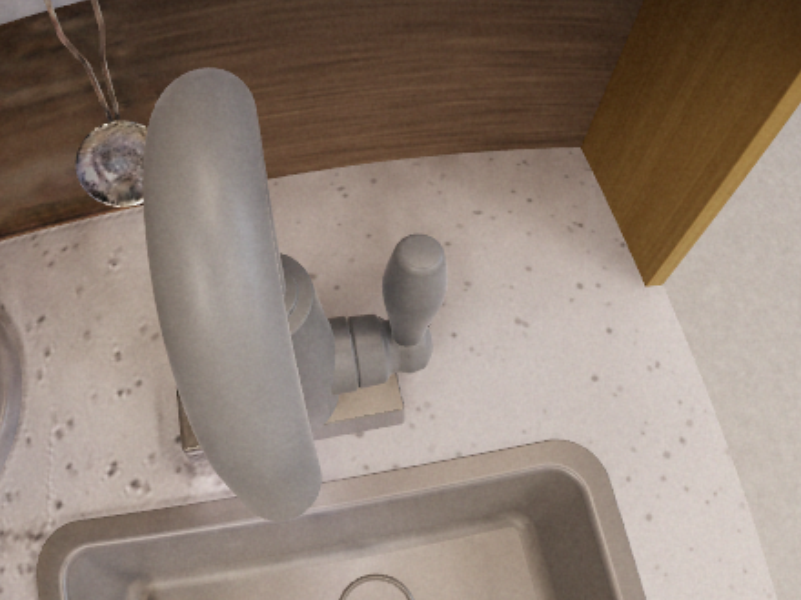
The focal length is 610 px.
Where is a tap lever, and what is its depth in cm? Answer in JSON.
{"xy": [408, 260], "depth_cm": 18.3}
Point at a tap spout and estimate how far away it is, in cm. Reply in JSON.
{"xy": [252, 350], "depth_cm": 8.1}
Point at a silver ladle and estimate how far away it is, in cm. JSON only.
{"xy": [121, 166], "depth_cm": 22.0}
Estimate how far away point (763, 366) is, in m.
1.051
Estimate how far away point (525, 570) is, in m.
0.318
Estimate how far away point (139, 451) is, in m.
0.246
